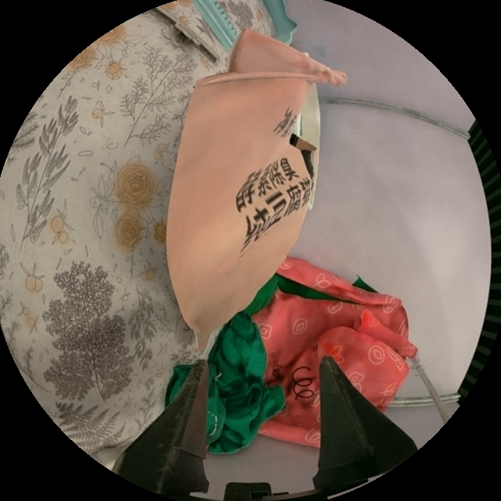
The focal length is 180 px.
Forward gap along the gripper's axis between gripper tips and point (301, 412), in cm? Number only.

11.9

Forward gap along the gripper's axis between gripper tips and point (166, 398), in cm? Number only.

5.4

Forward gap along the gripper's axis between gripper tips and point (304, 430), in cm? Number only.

6.1

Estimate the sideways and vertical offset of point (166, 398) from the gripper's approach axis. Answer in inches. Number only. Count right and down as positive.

[-5.4, 6.7]

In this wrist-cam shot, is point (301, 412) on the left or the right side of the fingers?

right

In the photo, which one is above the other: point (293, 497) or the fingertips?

the fingertips

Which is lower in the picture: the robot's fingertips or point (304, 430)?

point (304, 430)

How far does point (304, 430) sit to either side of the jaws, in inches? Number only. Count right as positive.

4.4

